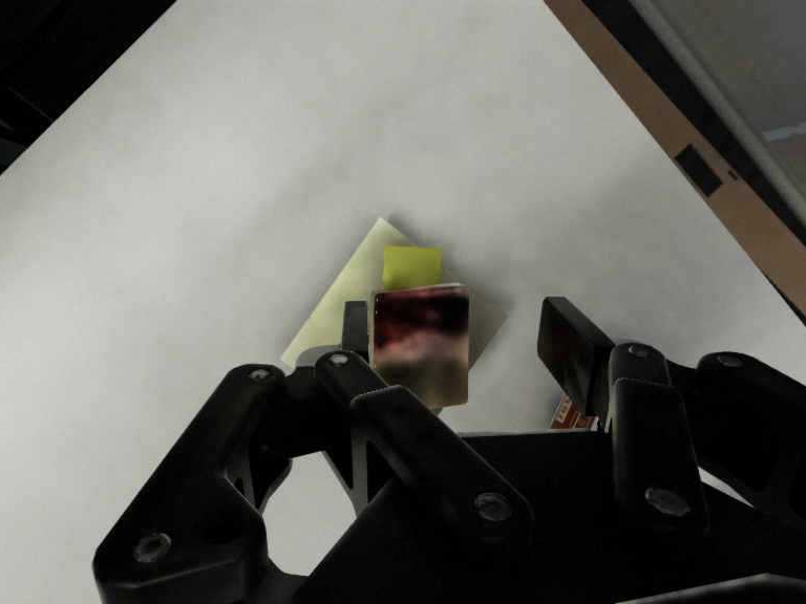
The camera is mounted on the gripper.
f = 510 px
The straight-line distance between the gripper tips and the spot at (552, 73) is 0.143 meters.
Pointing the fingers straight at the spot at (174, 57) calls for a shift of 0.106 meters to the left and 0.084 meters up.
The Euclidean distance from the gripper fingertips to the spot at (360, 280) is 0.059 meters.
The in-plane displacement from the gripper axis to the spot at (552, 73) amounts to 0.061 meters to the right and 0.078 meters up.
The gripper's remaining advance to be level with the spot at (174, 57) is 0.083 meters.
